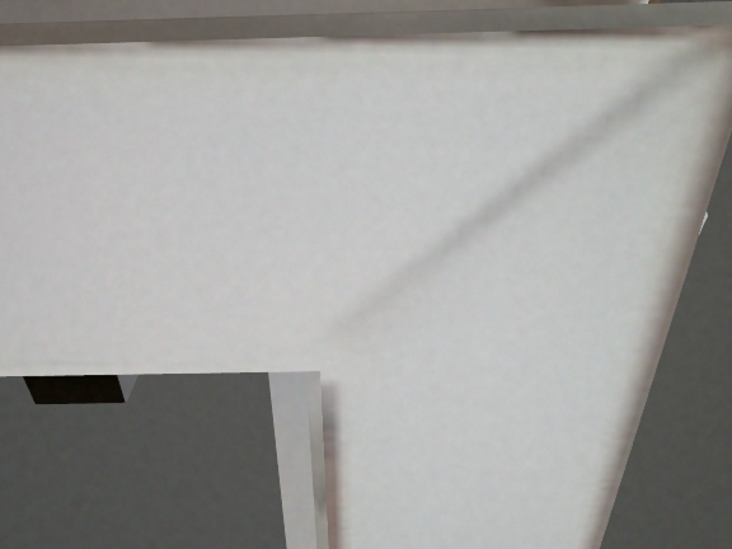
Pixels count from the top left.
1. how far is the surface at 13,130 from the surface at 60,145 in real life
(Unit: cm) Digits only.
0.5
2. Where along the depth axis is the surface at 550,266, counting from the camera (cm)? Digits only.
8.4
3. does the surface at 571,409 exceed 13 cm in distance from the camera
No.
